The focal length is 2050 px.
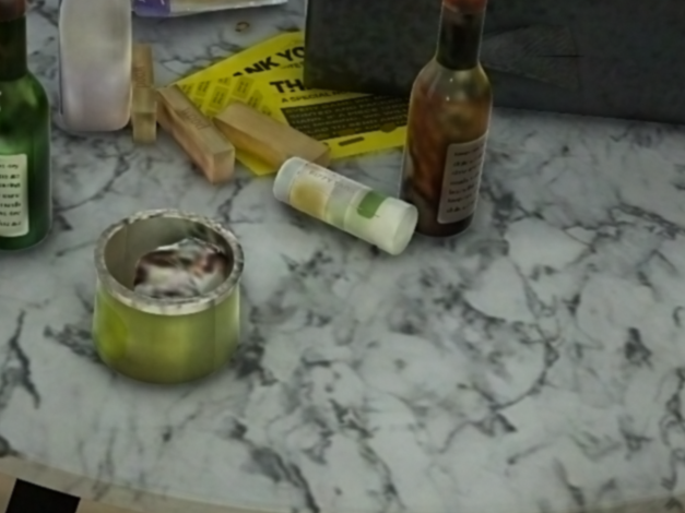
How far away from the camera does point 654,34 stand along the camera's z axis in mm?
1317

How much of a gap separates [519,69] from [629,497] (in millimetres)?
341

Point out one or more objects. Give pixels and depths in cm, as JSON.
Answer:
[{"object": "yellow leaflet", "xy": [291, 45], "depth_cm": 139.6}, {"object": "wooden plank", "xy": [215, 164], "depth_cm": 126.9}, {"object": "open can", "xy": [180, 318], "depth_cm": 111.1}, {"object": "white bottle", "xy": [95, 44], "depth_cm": 125.4}, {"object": "white tube", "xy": [318, 201], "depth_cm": 124.3}, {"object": "brown sauce bottle", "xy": [443, 114], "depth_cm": 119.5}]

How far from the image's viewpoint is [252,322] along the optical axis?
3.896ft

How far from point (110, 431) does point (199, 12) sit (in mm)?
390

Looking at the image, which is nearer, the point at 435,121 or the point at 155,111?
the point at 435,121

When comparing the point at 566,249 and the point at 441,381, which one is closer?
the point at 441,381

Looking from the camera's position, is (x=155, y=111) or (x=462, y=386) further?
(x=155, y=111)

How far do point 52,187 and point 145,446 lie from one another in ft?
0.752

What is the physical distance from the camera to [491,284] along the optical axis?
1231 millimetres

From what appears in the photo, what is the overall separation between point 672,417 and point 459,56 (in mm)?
239

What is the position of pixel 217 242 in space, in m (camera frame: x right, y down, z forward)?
(-0.070, -0.008, 1.156)

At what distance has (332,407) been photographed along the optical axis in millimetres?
1140

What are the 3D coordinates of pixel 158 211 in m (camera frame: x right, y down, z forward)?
(-0.104, -0.026, 1.158)

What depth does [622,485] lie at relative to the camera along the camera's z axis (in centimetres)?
111.3

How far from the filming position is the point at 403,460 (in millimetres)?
1114

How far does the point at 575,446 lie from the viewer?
3.714 feet

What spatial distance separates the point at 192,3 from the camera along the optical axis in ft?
4.601
